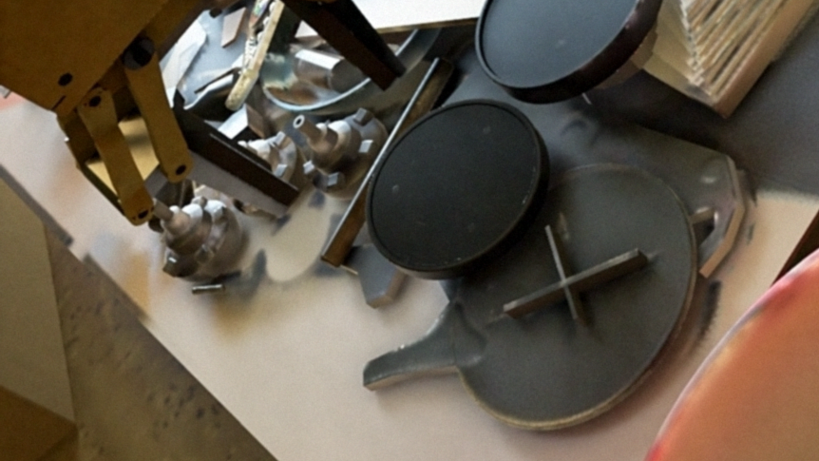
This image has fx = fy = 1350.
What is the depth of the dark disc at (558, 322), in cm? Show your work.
Physical size ≈ 9.7 cm
Edges: (482, 409), (673, 193)
Size in pixels = √((673 - 482)² + (409 - 193)²) = 288 px
Distance from the camera = focal length × physical size / size in pixels = 1350 × 9.7 / 288 = 45.5 cm
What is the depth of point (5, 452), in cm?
123.7
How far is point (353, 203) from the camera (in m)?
0.546
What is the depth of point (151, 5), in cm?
37.0
